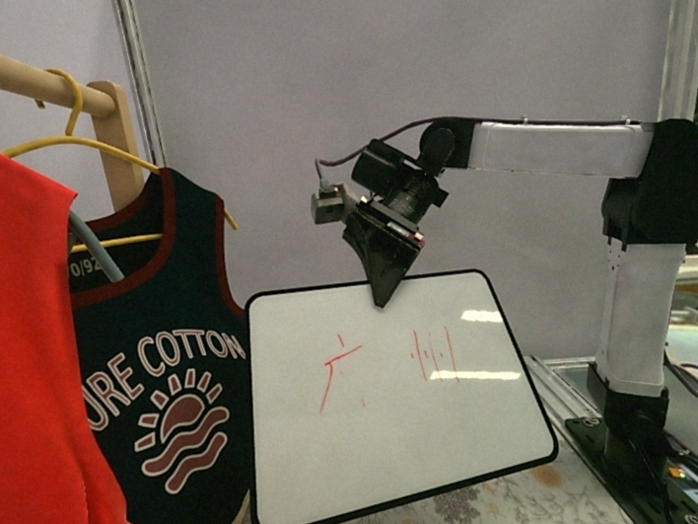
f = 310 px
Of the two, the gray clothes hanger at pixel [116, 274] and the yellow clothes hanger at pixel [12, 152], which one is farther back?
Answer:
The yellow clothes hanger.
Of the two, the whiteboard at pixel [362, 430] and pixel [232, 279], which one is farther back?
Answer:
Pixel [232, 279].
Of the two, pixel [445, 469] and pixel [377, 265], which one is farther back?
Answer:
Pixel [377, 265].
